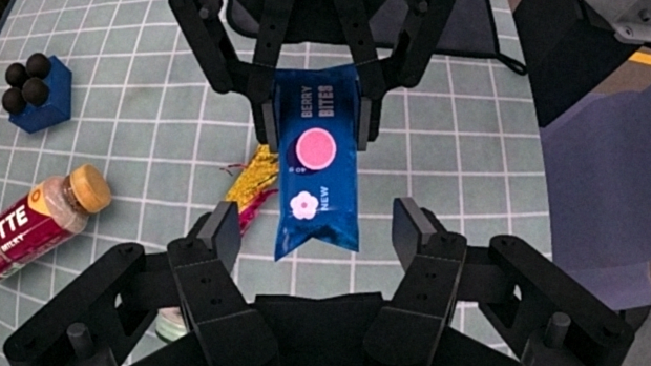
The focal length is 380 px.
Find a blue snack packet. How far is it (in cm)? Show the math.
Location: (306, 99)
Opposite edges: (315, 69), (316, 238)
Apparent size = √((316 - 315)² + (238 - 69)²) = 169 px
True size ≈ 10.0 cm
Distance from the camera = focal length × true size / apparent size = 380 × 10.0 / 169 = 22.5 cm
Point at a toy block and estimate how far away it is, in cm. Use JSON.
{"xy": [51, 82], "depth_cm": 31.5}
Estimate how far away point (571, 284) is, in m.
0.07
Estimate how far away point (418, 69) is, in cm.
18.2
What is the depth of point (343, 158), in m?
0.20
